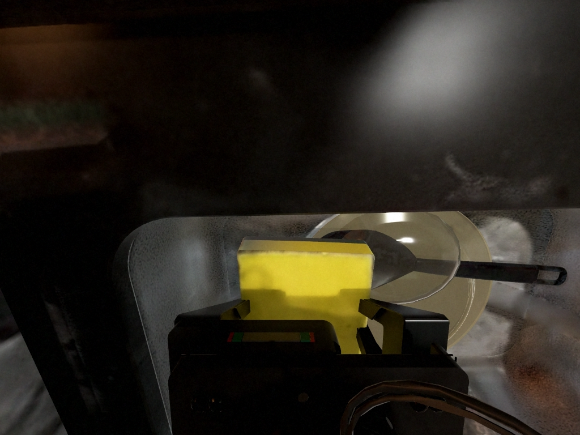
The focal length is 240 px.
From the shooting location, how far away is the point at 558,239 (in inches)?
10.28

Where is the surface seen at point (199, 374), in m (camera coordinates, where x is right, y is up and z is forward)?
(-0.030, -0.053, 0.081)

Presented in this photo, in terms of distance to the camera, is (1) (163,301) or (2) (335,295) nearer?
(2) (335,295)

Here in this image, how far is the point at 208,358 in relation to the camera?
0.277 feet

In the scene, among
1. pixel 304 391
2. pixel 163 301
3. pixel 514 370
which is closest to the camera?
pixel 304 391

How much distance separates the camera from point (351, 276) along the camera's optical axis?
0.492 feet

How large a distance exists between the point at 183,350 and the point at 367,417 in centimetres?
7.5

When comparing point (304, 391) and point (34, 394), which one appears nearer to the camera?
point (304, 391)

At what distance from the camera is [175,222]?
226 mm

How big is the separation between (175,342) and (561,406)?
42.3 cm

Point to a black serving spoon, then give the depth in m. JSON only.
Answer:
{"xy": [487, 271], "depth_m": 0.242}

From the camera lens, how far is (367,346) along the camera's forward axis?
153 millimetres

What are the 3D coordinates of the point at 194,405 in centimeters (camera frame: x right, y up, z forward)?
(-3.2, -6.3, 8.0)

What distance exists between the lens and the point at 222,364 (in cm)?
8.2

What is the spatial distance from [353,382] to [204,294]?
238 millimetres

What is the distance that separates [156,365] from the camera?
0.686 ft

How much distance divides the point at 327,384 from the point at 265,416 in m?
0.021

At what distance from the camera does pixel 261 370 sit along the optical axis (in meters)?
0.081
